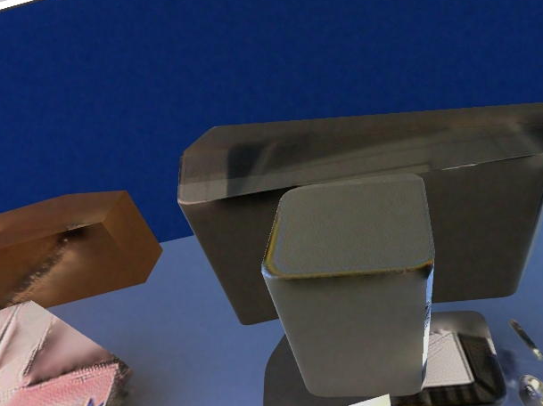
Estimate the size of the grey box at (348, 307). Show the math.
Real span ≈ 22.7 cm
Opposite edges: (346, 179), (350, 396)
Span in the image = √((350 - 346)² + (396 - 179)²) = 217 px
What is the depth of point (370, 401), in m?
0.382
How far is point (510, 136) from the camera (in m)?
0.353
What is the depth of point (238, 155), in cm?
43.8
